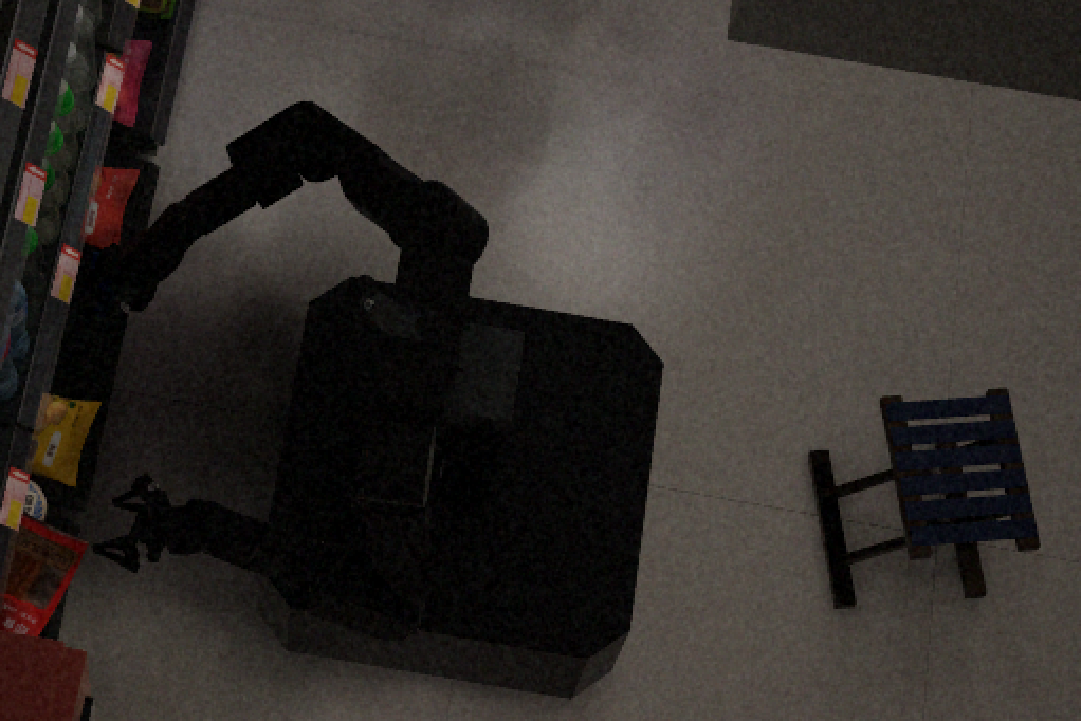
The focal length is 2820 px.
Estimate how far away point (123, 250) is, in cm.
468.1
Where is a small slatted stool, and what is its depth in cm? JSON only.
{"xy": [927, 514], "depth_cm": 467.3}
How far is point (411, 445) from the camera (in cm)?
412.5
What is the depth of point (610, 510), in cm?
462.5
